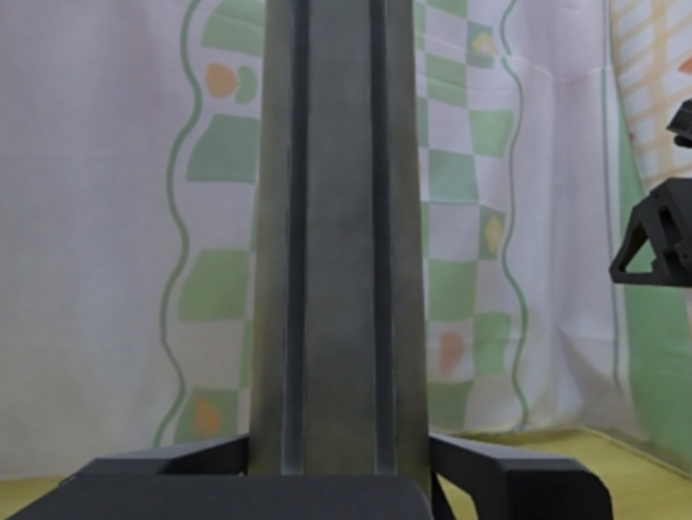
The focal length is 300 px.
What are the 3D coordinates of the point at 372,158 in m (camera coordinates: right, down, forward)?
(0.010, -0.041, 0.116)

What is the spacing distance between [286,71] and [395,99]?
1.70 inches

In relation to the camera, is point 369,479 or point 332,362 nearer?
point 369,479

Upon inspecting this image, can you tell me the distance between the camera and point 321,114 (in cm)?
10.9

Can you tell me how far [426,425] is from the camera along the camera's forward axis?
10.3cm

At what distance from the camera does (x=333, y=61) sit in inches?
4.32

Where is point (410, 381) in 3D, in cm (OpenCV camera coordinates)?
(2.2, 4.0, 10.4)

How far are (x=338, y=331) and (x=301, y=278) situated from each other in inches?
0.96

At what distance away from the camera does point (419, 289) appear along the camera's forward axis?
0.345 feet

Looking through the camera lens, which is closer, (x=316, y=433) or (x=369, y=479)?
(x=369, y=479)

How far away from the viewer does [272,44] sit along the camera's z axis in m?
0.110

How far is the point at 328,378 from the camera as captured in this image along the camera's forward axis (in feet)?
0.340

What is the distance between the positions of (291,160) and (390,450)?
0.114 meters

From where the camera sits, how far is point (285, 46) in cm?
11.0

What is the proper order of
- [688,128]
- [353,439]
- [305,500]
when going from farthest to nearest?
[688,128], [353,439], [305,500]

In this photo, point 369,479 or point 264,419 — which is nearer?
point 369,479

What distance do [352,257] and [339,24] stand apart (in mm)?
92

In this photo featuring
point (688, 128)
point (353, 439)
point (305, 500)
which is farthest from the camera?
point (688, 128)

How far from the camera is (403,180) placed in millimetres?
107

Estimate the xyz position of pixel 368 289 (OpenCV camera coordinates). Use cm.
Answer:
(0.8, 1.0, 10.5)

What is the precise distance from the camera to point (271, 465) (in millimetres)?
102

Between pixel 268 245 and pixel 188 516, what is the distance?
2.81 inches
